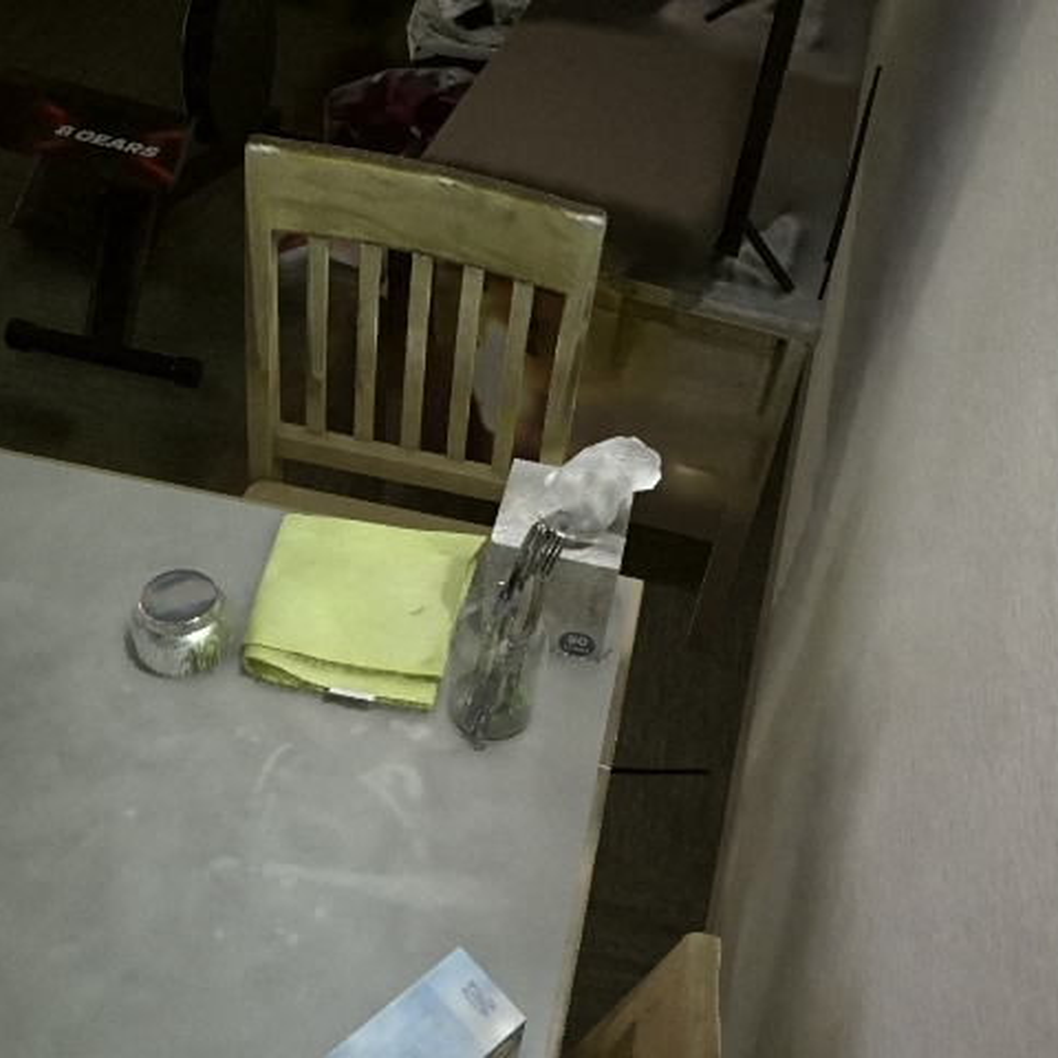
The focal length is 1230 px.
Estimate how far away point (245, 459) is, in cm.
229.1
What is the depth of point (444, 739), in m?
1.038
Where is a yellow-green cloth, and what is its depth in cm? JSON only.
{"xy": [382, 583], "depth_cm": 111.5}
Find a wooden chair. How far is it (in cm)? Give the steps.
Location: (389, 195)
Edge pixels: (245, 317), (579, 375)
Size in the image = sqrt((579 - 245)^2 + (375 - 317)^2) = 339 px
Actual size: about 41.4 cm
Distance = focal length * actual size / size in the image = 1230 * 41.4 / 339 = 150.2 cm
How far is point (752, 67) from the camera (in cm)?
214.9
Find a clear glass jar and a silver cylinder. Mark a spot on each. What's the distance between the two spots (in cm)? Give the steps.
Clear glass jar: at (474, 684), depth: about 97.3 cm
Silver cylinder: at (162, 605), depth: about 101.5 cm
Offset in the image plane: about 27.1 cm
Depth offset = 101.5 - 97.3 = 4.2 cm
Distance = sqrt(offset in the image plane^2 + depth offset^2) = sqrt(27.1^2 + 4.2^2) = 27.4 cm
